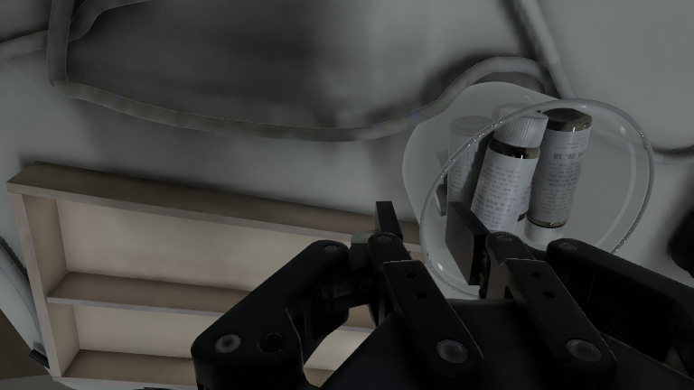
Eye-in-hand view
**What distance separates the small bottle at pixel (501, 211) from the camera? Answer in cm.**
~18.2 cm

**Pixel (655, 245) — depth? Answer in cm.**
~29.9 cm

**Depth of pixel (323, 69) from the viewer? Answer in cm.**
~20.8 cm

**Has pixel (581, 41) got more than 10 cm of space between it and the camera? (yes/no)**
Yes

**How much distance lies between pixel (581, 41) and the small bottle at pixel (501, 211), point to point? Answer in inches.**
~4.6 in

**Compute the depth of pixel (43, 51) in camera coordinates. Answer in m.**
~0.192 m

